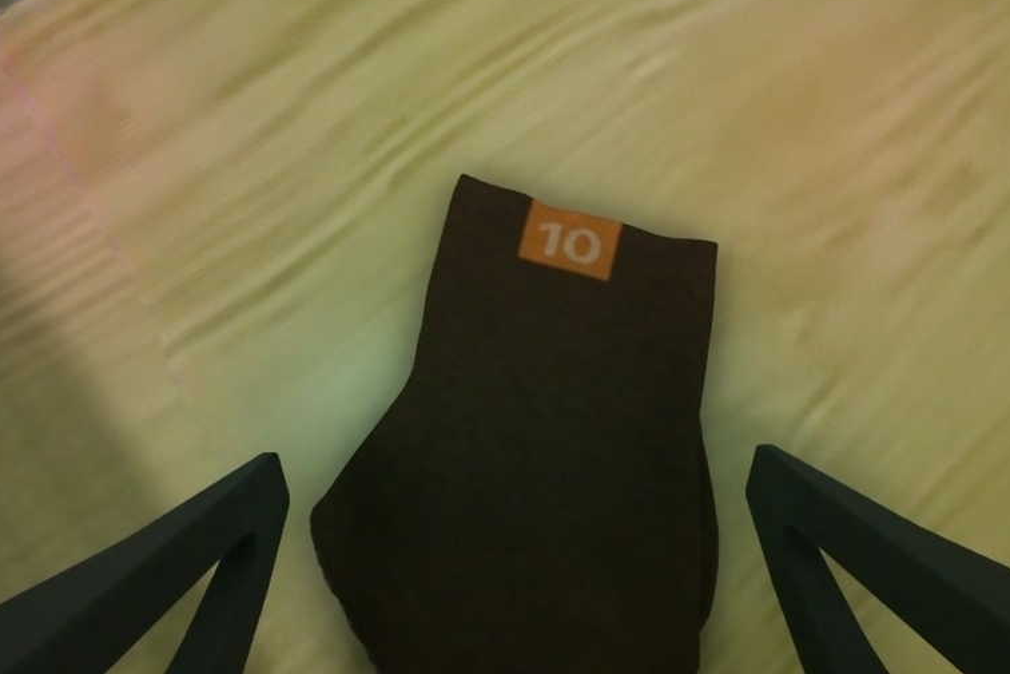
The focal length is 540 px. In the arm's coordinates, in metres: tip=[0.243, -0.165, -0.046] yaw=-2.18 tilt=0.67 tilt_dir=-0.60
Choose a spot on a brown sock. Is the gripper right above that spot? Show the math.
Brown sock: pixel (533, 598)
Spot straight below the gripper: (515, 456)
Offset right in the image ≈ 0.004 m
Offset up in the image ≈ -0.036 m
Image right, in the arm's axes = (cos(yaw), sin(yaw)) = (cos(-2.18), sin(-2.18)) = (-0.572, -0.820)
Image up, in the arm's axes = (-sin(yaw), cos(yaw)) = (0.820, -0.572)
Move = offset right × image right + offset up × image up = 0.004 × (-0.572, -0.820) + (-0.036) × (0.820, -0.572) = (-0.032, 0.017) m
Goal = tip + move = (0.243, -0.165) + (-0.032, 0.017) = (0.211, -0.148) m
Length of the move = √((-0.032)² + 0.017²) = 0.036 m
Lined up (within 0.02 m)? 0.036 ≥ 0.02, so no
